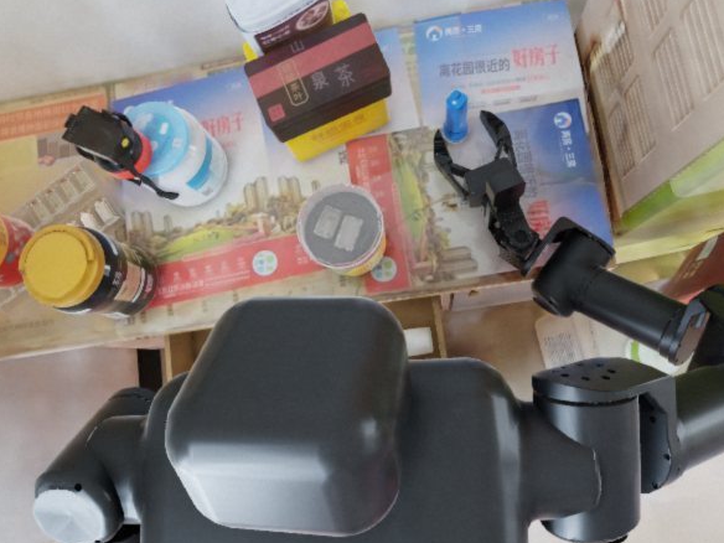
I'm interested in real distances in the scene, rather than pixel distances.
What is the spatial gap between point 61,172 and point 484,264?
82.0 centimetres

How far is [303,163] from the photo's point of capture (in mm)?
1056

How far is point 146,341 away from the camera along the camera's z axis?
1.462m

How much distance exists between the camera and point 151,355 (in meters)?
1.703

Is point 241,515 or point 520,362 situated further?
point 520,362

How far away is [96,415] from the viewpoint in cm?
58.5

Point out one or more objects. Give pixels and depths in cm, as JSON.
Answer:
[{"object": "small blue flashlight", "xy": [459, 128], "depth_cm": 97.3}, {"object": "black jar", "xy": [117, 285], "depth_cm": 91.8}, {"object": "white jar", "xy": [200, 172], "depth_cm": 97.0}]

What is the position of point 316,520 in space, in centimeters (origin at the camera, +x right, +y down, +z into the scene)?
(-2.8, 15.3, 35.5)

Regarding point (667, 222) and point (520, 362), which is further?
point (520, 362)

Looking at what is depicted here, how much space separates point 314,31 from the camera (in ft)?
2.974

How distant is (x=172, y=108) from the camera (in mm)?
925

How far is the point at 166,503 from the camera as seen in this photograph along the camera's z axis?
48.3 cm

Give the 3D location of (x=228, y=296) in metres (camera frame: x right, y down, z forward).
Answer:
(-0.238, 0.045, 1.034)

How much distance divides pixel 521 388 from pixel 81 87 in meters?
1.296

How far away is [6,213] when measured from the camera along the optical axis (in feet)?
3.679

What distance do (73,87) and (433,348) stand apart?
87.7cm

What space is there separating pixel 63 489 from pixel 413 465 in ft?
0.998

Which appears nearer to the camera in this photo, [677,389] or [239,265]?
[677,389]
